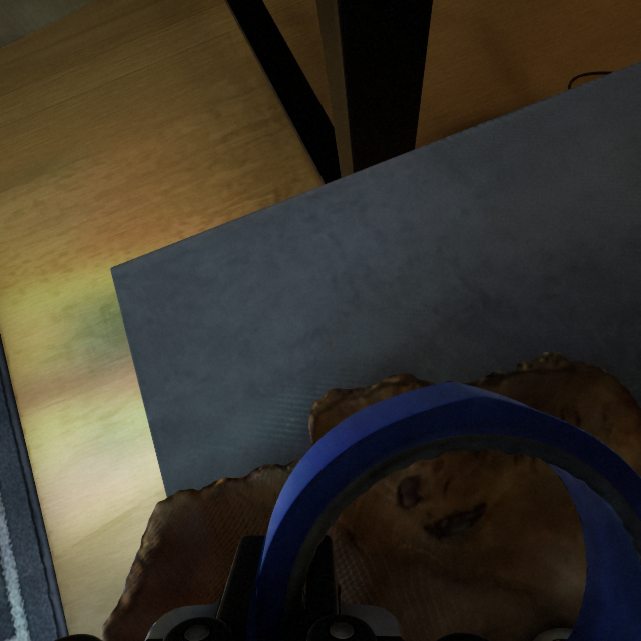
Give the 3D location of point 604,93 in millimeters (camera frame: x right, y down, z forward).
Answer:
(150, -120, 262)

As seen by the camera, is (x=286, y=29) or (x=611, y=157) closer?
(x=611, y=157)

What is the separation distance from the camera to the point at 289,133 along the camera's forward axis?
115.6 centimetres

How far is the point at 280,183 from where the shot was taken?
1.125m

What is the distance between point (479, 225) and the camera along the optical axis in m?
0.252

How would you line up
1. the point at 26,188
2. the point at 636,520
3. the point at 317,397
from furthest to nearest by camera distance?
the point at 26,188 > the point at 317,397 > the point at 636,520

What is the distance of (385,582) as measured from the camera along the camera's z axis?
193mm

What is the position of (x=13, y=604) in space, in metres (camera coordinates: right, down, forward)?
(-0.592, 0.548, 0.957)

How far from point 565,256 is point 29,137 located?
1381 millimetres

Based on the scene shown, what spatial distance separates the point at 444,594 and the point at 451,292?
13.2 centimetres

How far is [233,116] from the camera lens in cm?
118.7

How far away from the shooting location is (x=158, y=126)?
1206 millimetres

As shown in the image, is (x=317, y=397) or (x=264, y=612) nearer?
(x=264, y=612)

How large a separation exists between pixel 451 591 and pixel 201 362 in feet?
0.497

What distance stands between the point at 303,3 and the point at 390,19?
974mm

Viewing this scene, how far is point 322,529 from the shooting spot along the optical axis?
10.7 cm

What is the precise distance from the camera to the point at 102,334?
3.561 feet
